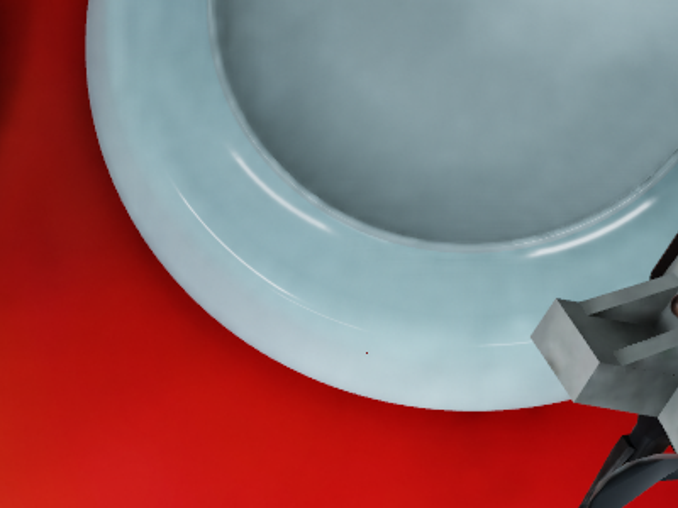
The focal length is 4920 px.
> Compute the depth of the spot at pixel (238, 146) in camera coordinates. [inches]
~44.0 inches
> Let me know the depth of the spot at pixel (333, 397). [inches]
~44.4 inches
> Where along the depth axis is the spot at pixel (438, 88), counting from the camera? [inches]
~44.1 inches
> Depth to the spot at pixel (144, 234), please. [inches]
~44.6 inches
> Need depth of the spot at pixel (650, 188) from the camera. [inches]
~43.6 inches
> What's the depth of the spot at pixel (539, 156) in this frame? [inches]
~43.8 inches
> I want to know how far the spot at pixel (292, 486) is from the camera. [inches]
~44.1 inches
